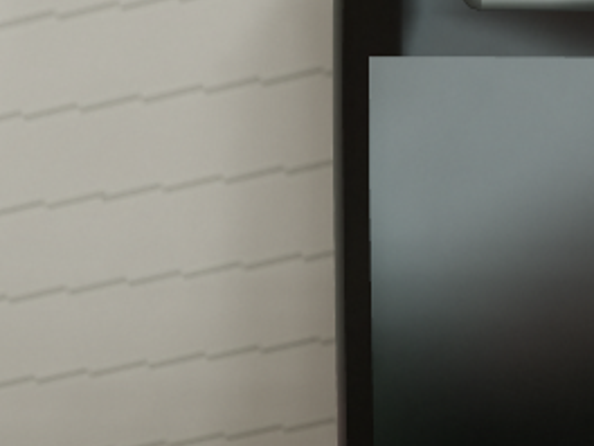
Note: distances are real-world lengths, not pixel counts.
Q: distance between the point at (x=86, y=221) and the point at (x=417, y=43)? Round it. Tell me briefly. Somewhere around 2 in.
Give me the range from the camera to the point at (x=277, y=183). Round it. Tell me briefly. Looks like 5 in.
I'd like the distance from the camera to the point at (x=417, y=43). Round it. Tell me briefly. Close to 3 in.
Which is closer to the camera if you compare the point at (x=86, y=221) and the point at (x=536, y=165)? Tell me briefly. Should be the point at (x=536, y=165).
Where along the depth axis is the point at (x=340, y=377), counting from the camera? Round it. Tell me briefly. Maybe 3 in.
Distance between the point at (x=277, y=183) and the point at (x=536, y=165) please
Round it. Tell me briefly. Around 2 in, point to point.
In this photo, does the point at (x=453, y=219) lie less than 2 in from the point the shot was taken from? no
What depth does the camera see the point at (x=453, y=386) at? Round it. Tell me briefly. Around 3 in.
